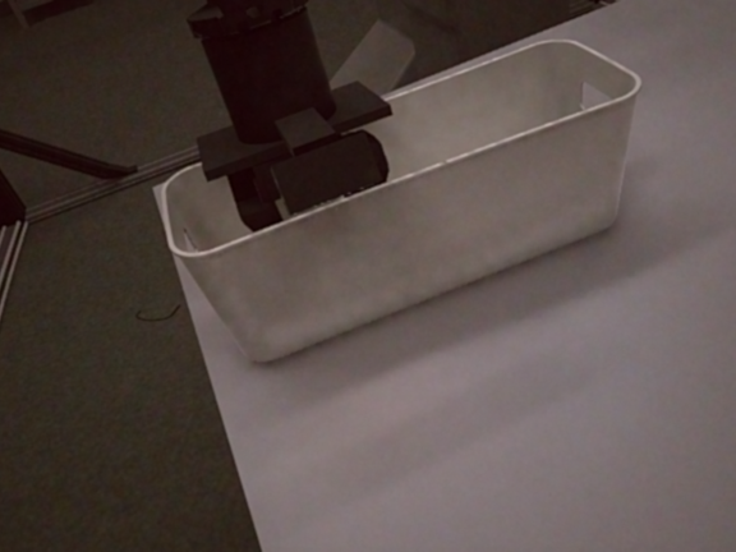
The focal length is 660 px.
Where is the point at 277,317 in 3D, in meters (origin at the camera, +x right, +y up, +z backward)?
(-0.051, -0.024, -0.372)

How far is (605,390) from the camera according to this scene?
33.2 cm

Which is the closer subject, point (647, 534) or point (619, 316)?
point (647, 534)

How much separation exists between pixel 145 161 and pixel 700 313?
1914 millimetres

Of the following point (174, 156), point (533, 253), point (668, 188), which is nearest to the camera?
point (533, 253)

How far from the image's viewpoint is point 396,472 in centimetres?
32.2

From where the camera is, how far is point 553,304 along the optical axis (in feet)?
1.256

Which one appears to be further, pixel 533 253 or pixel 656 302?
pixel 533 253

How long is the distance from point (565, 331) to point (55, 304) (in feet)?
4.803

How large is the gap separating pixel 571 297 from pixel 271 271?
0.573 ft

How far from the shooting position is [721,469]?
28.9 centimetres

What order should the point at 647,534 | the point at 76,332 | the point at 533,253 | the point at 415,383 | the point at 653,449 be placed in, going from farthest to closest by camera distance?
1. the point at 76,332
2. the point at 533,253
3. the point at 415,383
4. the point at 653,449
5. the point at 647,534

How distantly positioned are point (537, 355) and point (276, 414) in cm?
14.7

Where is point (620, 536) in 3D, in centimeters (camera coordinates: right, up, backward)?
(10.6, -10.9, -27.7)

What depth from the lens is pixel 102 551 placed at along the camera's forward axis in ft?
3.384

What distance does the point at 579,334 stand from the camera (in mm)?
363

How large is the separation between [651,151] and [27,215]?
1.838 metres

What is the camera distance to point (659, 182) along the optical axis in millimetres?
446

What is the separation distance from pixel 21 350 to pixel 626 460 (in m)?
1.456

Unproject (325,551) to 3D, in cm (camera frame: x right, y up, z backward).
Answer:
(-2.0, -12.6, -29.9)

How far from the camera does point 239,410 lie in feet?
1.223

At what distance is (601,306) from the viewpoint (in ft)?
1.229
